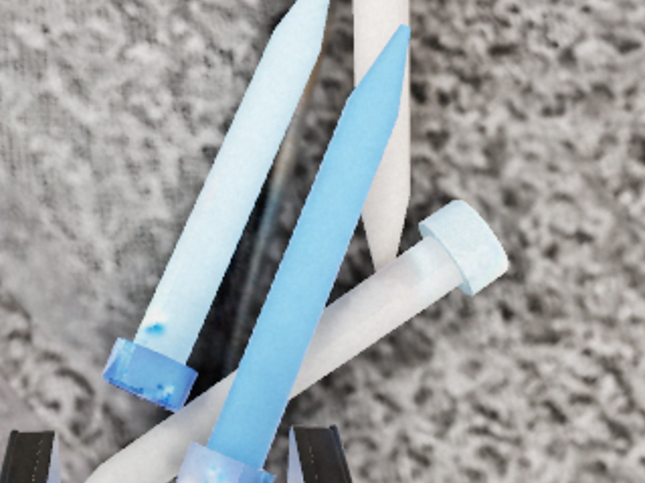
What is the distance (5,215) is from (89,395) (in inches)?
2.07

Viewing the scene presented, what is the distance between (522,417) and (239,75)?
114 millimetres

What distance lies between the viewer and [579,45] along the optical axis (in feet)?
0.962

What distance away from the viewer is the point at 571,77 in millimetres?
292

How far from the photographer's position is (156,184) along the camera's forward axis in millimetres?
279

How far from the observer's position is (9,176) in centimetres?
27.6

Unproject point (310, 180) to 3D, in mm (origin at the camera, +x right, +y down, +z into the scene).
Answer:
(-4, -16, 282)

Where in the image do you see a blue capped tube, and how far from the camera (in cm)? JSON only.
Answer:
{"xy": [290, 322], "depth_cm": 25.3}

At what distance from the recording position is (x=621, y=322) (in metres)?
0.283

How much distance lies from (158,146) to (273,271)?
4.5 cm

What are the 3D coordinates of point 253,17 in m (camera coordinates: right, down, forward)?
(-0.019, -0.059, 0.288)

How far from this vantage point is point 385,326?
26.5 centimetres

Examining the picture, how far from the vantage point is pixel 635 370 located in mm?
282

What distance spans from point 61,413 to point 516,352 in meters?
0.117

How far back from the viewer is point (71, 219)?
10.85 inches
